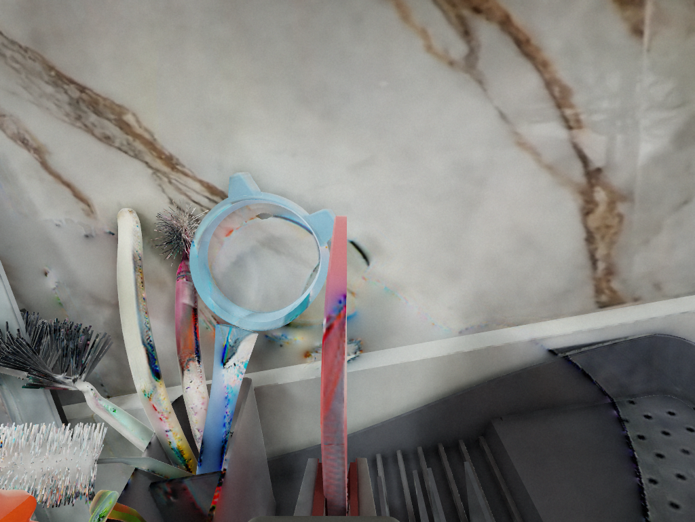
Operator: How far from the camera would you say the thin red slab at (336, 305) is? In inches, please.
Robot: 4.6
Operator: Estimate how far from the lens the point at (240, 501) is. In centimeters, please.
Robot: 26.1
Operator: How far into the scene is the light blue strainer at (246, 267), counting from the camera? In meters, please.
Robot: 0.325
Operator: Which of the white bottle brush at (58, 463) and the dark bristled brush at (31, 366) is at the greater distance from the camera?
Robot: dark bristled brush
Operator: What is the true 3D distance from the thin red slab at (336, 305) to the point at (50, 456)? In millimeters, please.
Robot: 219
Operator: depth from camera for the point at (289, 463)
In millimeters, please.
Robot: 369
